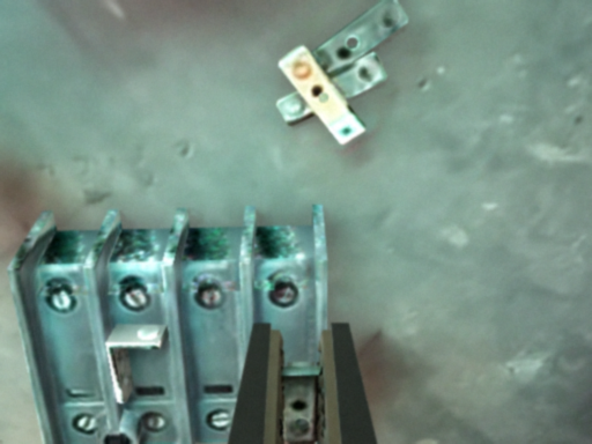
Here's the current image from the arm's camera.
1. Depth reading at the flat metal strip @ (371, 65) in centimeters? Number only.
16.7
2. How far off is the point at (289, 325) from whoever took this picture in centimeters? Number only.
18.5
3. How far from the camera would you say the point at (237, 434) is in centimeters? Number only.
11.3
4. what is distance of the point at (66, 431) to the camera
Report lengths in centimeters. Number only.
20.1
